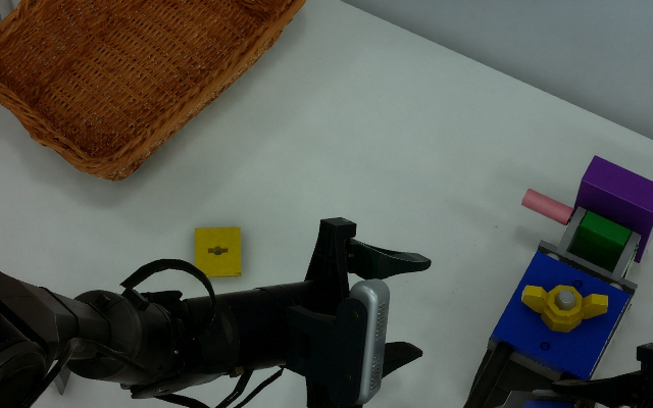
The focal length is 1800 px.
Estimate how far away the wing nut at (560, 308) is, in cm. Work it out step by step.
Physical size ≈ 6.5 cm
Edge pixels: (524, 303), (601, 314)
Size in pixels = √((601 - 524)² + (314 - 303)²) = 78 px
Depth = focal length × physical size / size in pixels = 1800 × 6.5 / 78 = 150.0 cm
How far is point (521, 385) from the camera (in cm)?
155.8
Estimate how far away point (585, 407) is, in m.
1.324
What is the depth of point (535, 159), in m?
1.714
